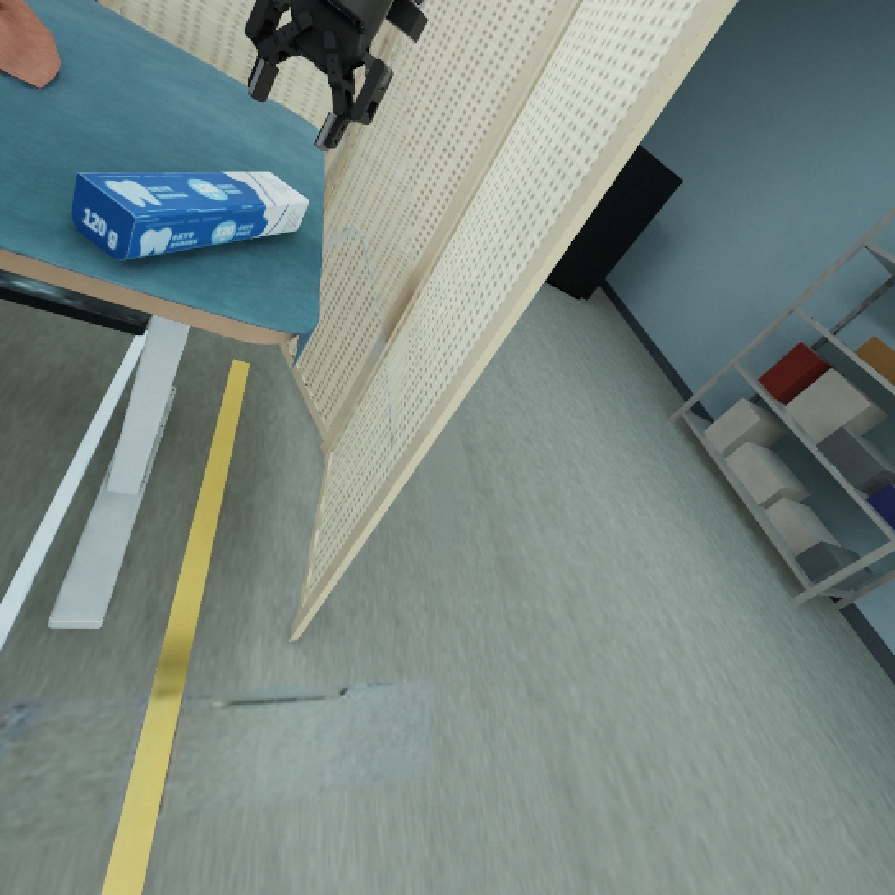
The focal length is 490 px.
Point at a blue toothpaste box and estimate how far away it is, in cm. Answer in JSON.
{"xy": [105, 199], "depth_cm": 38.2}
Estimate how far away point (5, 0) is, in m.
0.550
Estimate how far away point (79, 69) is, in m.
0.592
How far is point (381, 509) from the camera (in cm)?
76.8
